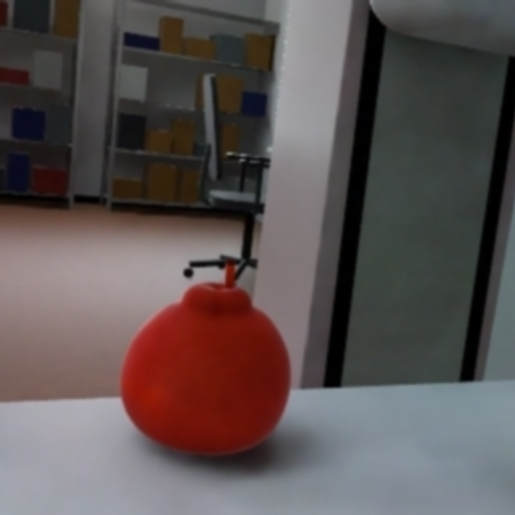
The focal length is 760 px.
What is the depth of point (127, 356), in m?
0.37
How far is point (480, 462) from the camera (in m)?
0.40
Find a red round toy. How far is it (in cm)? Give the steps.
Pixel: (211, 387)
Edges: (139, 429), (274, 326)
Span in pixels = √((274 − 139)² + (429 − 326)²) = 170 px
Real span ≈ 8.1 cm
Depth = focal length × real span / span in pixels = 760 × 8.1 / 170 = 36.2 cm
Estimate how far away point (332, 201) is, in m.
0.72
